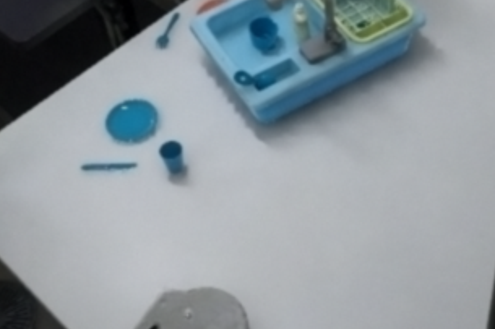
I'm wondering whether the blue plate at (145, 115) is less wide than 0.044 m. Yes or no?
No.
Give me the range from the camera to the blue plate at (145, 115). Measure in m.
1.64 m.
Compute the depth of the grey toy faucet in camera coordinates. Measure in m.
1.59 m.
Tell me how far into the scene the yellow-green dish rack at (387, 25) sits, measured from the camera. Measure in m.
1.66 m.
